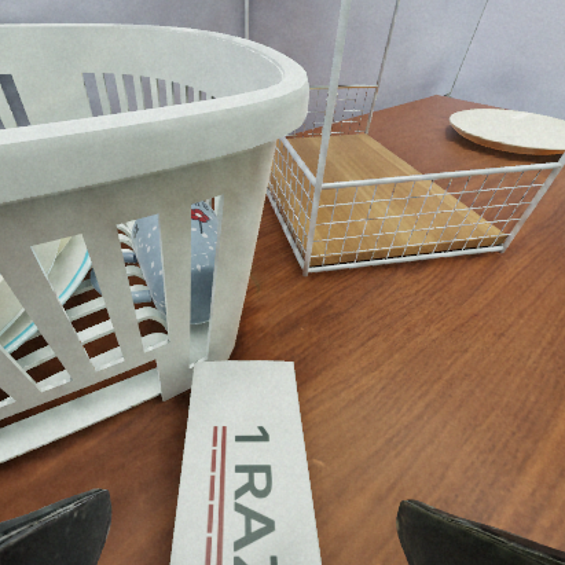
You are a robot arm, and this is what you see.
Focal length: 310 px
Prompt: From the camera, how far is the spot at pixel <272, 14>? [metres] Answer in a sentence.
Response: The range from the camera to the spot at pixel <272, 14> is 0.423 metres.

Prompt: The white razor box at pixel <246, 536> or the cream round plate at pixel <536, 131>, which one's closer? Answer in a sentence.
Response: Of the two, the cream round plate at pixel <536, 131> and the white razor box at pixel <246, 536>, the one nearest the camera is the white razor box.

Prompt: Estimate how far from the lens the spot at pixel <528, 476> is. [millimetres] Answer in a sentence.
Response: The distance between the lens and the spot at pixel <528, 476> is 181 millimetres.

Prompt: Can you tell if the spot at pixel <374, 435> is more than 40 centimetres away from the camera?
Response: No.

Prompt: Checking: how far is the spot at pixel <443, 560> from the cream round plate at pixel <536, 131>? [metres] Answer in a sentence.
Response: Measured in 3D, the distance from the spot at pixel <443, 560> to the cream round plate at pixel <536, 131> is 0.733 metres.

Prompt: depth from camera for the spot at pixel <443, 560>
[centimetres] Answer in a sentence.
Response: Relative to the camera, the spot at pixel <443, 560> sits at a depth of 7.1 centimetres.

